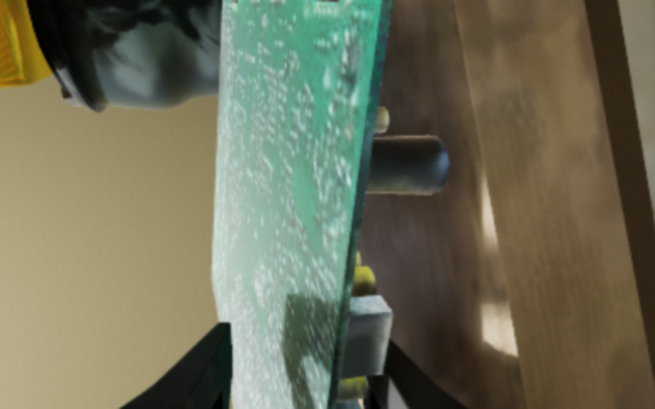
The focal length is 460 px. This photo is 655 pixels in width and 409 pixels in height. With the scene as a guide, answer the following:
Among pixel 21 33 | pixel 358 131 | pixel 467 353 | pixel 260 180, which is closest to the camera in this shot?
pixel 358 131

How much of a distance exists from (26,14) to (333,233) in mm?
216

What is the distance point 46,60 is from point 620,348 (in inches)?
10.36

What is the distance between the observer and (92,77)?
0.777 feet

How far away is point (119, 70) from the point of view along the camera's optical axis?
232mm

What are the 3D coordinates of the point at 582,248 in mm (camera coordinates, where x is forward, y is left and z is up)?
(74, -39, -6)

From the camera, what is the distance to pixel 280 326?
0.114 meters

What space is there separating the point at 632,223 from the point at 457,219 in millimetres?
92

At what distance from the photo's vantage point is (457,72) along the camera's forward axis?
2.75 inches

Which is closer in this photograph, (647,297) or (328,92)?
(328,92)

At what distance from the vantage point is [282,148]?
0.109 m

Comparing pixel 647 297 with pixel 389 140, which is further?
pixel 647 297

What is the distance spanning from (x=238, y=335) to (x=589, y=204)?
13.6 cm

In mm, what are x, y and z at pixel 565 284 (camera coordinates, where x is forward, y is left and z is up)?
(74, -36, -12)

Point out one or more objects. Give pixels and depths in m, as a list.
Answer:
- large green circuit board (292, 56): 0.098 m

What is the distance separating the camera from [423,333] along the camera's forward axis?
107 millimetres

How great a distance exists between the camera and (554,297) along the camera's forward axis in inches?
2.91

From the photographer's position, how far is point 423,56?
0.258ft
